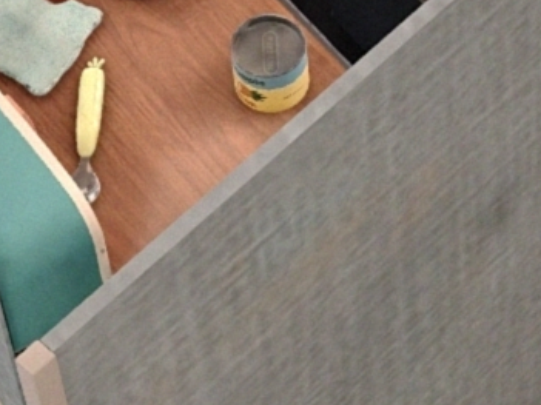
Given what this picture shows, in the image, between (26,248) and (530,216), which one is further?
(530,216)

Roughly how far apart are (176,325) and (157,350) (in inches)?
0.99

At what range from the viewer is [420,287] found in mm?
2720

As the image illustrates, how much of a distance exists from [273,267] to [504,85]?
286mm

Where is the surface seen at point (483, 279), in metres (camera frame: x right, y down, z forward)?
(0.203, 0.074, 2.829)

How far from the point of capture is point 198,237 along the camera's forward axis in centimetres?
230.9

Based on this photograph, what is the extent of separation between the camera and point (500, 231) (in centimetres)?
278.6

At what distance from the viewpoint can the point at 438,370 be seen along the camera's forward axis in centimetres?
288.9

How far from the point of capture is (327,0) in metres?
3.306

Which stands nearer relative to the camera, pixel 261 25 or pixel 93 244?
pixel 93 244

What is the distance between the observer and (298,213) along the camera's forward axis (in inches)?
95.30

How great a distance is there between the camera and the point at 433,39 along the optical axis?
241.1cm

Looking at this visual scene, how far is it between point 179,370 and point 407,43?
0.329m

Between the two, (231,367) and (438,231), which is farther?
(438,231)

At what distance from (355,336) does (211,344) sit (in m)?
0.257

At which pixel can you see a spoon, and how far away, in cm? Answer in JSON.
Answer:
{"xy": [93, 187], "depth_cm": 254.7}

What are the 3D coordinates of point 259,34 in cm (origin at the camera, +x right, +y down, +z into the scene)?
(-0.9, -14.6, 256.5)

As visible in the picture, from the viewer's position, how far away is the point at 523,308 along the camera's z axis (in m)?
2.963
